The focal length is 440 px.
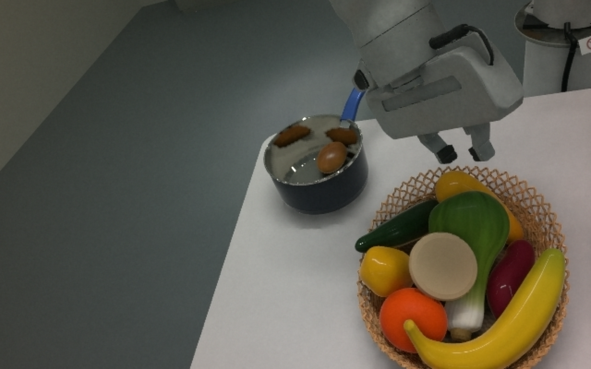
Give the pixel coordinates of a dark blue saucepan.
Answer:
(291,172)

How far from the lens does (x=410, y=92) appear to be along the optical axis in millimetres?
479

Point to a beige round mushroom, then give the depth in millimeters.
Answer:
(446,253), 508 millimeters

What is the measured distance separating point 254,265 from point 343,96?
171.3 cm

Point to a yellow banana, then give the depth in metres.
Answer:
[507,333], 0.451 metres

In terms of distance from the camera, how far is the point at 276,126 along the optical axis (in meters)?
2.260

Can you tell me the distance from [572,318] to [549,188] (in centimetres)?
20.4

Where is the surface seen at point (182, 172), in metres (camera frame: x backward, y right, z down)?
(-2.223, -0.576, -0.059)

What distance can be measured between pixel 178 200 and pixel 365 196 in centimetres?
150.9

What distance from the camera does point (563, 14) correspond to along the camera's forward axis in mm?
884

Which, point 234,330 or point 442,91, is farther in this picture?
point 234,330

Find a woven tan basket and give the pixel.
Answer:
(536, 240)

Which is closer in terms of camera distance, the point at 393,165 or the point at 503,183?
the point at 503,183

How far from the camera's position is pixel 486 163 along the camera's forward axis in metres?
0.700

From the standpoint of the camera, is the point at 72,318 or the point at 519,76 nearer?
the point at 72,318

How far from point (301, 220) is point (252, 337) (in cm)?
21.0

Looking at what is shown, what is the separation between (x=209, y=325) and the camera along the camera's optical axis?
0.643m

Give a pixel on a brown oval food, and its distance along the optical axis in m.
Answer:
(338,153), 0.765 m

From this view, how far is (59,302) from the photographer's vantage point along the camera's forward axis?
6.039 ft

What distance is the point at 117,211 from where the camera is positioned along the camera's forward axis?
84.91 inches

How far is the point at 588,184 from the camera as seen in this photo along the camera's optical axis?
61.9 centimetres

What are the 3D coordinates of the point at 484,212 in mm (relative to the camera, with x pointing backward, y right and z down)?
(-530, 229, 34)
